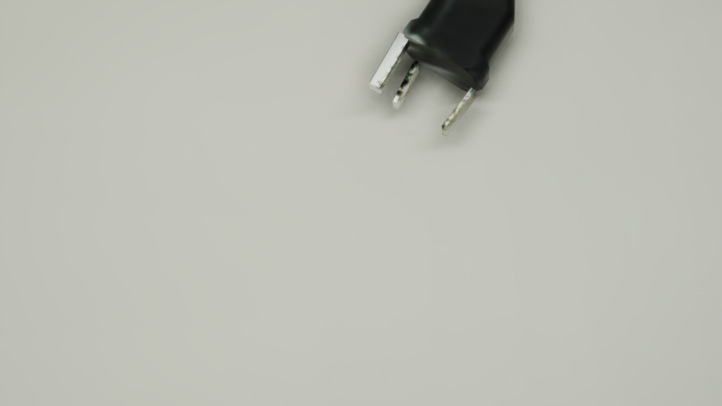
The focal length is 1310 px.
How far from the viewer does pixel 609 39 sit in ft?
1.428

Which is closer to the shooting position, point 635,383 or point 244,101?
point 635,383

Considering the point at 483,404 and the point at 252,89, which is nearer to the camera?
the point at 483,404

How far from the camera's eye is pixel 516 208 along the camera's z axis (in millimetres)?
418

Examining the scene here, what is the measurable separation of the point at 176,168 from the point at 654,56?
0.161 metres

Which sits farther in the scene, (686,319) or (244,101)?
(244,101)

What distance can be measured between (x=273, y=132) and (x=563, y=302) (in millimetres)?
109

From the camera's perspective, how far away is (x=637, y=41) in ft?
1.425

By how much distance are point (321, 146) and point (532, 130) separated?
0.069 metres

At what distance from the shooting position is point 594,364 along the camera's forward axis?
0.400 meters

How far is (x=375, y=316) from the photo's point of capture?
1.343 ft

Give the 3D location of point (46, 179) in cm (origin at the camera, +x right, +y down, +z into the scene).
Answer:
(-10.3, -0.8, 43.2)

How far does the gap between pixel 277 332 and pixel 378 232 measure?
45mm

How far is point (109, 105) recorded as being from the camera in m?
0.440

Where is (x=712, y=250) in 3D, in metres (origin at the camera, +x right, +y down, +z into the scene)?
(0.110, 0.015, 0.409)

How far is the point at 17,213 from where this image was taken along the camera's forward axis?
1.407 feet

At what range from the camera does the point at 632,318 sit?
15.90 inches
